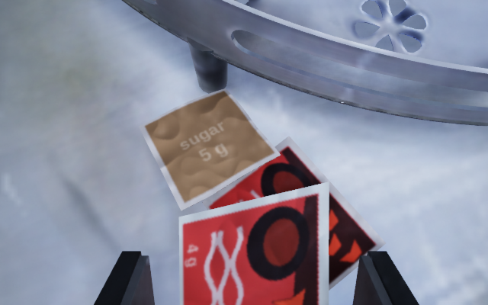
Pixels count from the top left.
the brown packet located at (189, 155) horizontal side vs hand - left
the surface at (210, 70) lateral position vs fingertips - left by 1.8 cm
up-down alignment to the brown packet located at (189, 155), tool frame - up by 3.5 cm
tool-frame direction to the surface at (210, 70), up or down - up
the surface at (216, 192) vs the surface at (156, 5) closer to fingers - the surface at (216, 192)
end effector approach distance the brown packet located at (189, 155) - 3.7 cm
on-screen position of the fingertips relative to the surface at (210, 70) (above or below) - below
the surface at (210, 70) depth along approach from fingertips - 4.7 cm
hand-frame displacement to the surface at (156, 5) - left by 3.5 cm, then up by 9.4 cm, then forward by 3.6 cm
